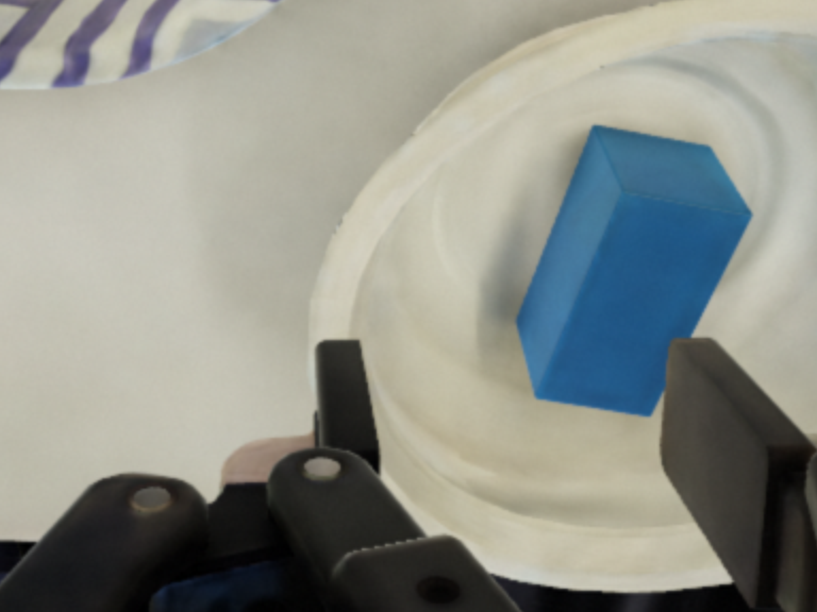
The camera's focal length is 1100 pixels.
[INFO] distance, fingertips to the blue block near (645, 285): 88 millimetres
[INFO] end effector aim correction toward pixel (526, 468): Right: 26 millimetres, then down: 66 millimetres
[INFO] pixel (526, 468) forward offset from the fingertips along the gripper's pointing direction: 93 millimetres
[INFO] pixel (475, 343) fingertip range: 118 millimetres
